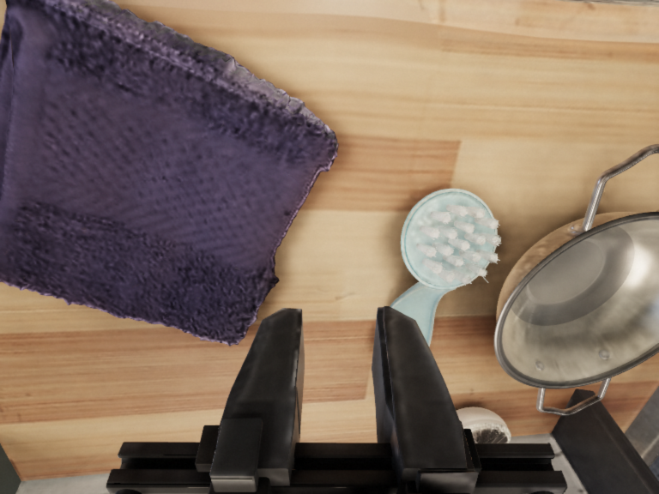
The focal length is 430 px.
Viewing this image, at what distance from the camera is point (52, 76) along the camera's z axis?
0.125m

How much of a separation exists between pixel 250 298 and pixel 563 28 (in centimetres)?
15.2

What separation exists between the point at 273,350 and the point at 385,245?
0.086 meters

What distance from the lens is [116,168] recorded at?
0.143 meters

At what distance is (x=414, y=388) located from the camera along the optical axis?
4.10 inches

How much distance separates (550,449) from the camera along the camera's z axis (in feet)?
0.332

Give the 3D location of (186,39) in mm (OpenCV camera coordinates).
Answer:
(-42, -61, 128)

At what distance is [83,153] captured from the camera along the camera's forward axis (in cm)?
13.9

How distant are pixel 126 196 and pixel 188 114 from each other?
0.123ft

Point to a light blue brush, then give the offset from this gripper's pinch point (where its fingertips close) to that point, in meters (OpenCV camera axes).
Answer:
(465,227), offset (0.049, -0.035, 0.028)

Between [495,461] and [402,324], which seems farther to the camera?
[402,324]

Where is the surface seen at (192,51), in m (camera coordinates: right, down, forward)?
(-0.041, -0.058, 0.128)

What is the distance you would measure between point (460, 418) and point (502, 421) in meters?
0.025

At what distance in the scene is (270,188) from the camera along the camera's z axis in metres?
0.156

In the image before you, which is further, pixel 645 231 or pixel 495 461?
pixel 645 231

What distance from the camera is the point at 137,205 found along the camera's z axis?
15.2cm

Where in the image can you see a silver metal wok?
(577, 339)

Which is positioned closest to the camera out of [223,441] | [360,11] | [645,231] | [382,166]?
[223,441]

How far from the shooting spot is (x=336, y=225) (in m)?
0.178
